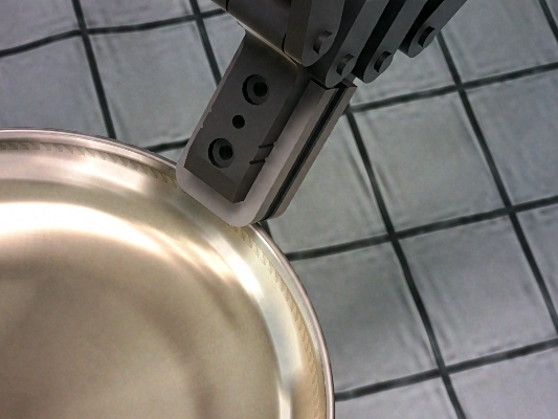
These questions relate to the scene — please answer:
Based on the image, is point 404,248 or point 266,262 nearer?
point 266,262

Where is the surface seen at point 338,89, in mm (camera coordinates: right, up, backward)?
(13, 26, -369)

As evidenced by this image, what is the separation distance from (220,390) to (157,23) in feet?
0.687

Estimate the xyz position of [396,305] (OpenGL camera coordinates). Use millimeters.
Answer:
(35, -28, -508)

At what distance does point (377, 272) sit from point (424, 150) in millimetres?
47

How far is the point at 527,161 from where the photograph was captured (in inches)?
21.10

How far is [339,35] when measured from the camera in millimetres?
348

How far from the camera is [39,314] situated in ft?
1.255

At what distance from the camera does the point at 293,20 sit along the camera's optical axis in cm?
32.9

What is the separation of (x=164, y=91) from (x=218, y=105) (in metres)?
0.181

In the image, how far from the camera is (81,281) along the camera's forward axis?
387 mm

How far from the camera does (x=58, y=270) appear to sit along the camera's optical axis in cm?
38.8

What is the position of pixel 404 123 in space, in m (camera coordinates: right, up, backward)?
(0.040, 0.027, -0.542)

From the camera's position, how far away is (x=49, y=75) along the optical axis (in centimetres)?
54.2

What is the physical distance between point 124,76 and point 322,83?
198 millimetres

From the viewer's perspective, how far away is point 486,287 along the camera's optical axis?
51.3 cm

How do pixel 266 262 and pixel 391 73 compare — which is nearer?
pixel 266 262

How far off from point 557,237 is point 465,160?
38 millimetres

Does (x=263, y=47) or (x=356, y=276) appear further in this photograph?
(x=356, y=276)

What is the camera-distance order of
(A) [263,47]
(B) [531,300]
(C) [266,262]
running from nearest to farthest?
(A) [263,47], (C) [266,262], (B) [531,300]

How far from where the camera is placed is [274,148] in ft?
1.201

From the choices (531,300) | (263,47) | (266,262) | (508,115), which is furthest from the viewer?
(508,115)

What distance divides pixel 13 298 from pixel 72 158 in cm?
3.4
